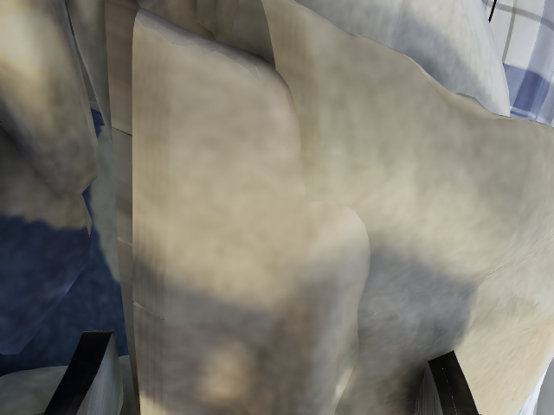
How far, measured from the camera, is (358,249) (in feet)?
0.35

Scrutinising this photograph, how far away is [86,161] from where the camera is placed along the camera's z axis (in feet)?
0.44

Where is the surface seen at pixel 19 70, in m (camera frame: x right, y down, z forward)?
(-0.048, -0.026, 0.125)

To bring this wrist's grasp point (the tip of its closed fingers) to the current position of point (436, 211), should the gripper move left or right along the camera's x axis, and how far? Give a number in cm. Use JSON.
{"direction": "right", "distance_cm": 2.9}

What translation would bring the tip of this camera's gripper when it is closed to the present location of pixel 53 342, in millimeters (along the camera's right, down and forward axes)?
(-60, 5, 28)

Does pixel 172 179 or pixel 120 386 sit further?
pixel 120 386

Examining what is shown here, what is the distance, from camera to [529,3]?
40.64 inches

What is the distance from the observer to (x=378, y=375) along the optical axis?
13.4cm

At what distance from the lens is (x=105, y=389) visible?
5.55 inches

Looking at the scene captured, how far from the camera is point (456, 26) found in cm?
17.4

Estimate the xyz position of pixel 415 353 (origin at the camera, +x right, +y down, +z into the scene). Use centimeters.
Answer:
(2.7, 2.9, 13.3)

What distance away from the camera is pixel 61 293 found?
14.8 cm

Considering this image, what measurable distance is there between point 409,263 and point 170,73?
0.173 ft

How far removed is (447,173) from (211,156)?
39 mm

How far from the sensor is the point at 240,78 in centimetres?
9.1

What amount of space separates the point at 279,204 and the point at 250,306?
0.065 feet

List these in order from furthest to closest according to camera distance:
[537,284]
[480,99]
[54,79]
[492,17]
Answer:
[492,17]
[480,99]
[537,284]
[54,79]

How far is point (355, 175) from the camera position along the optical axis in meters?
0.10

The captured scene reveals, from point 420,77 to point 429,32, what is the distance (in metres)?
0.07

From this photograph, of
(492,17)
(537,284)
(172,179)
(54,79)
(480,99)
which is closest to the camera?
(172,179)

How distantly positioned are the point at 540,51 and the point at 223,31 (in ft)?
3.59

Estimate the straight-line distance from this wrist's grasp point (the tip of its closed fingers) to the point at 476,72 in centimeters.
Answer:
9.7

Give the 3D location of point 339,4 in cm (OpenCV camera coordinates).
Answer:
(1.3, -4.3, 14.0)

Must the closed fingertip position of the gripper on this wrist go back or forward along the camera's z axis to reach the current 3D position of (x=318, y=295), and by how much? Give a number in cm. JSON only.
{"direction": "back", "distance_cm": 5.0}

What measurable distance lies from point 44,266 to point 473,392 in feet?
0.35

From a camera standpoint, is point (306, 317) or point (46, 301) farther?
point (46, 301)

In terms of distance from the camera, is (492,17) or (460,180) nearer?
(460,180)
